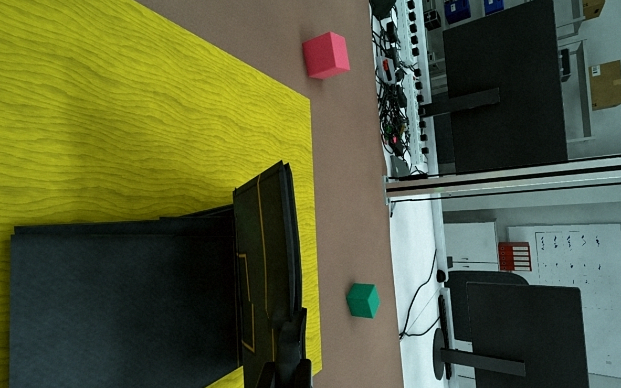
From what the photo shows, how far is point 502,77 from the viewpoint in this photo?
3.875ft

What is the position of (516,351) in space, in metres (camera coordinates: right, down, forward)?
(0.762, 0.584, 1.187)

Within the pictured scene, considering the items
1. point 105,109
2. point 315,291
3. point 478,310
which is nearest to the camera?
point 105,109

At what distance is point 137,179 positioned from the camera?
0.759 ft

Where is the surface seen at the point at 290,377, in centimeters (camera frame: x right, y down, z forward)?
(-0.9, 7.6, 13.2)

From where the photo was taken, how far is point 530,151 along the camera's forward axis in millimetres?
1143

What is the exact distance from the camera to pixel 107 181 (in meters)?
0.214

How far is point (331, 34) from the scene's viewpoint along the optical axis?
57.9 cm

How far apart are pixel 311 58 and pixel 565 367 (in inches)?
52.27

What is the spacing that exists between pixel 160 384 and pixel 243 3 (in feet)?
1.603

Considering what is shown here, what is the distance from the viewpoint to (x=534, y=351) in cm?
115.8

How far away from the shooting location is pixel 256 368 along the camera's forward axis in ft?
0.647

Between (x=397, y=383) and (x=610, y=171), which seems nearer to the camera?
(x=610, y=171)

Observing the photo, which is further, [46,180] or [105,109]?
[105,109]

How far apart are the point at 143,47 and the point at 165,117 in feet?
0.171

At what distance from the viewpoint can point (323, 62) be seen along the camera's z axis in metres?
0.595

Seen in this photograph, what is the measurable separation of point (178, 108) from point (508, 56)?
1.288 meters
